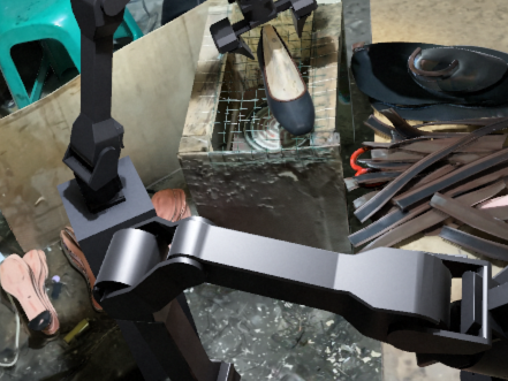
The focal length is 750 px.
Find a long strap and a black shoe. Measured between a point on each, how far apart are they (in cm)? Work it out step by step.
Long strap: pixel (440, 153), depth ≈ 113.2 cm
Black shoe: pixel (277, 62), depth ≈ 136.2 cm
Gap in the image plane ≈ 26.5 cm
Depth gap = 136.2 - 113.2 = 23.0 cm
Total distance = √(gap in the image plane² + depth gap²) = √(26.5² + 23.0²) = 35.1 cm
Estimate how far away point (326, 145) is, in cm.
132.2
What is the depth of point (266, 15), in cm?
127.5
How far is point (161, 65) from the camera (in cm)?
169.2
